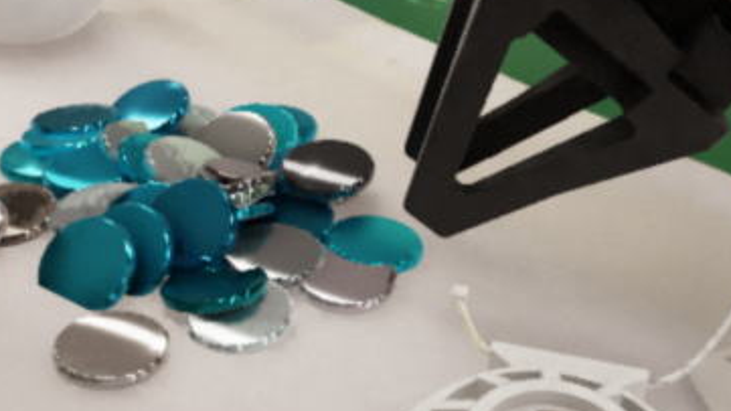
Looking at this photo, what's the depth of the mirror disc at (343, 239) (cm)?
=> 33.5 cm
Please give distance of the point at (274, 243) from the mirror disc at (343, 239). In cm, please.
=> 1.9 cm
Camera-to-point at (274, 243) range (cm)?
=> 32.8 cm
Please determine how far apart the point at (363, 241) and the point at (116, 280) are. In cm, please.
=> 6.7 cm
Would you say the point at (503, 37) lies more than 48 cm from where the camera is?
=> nope
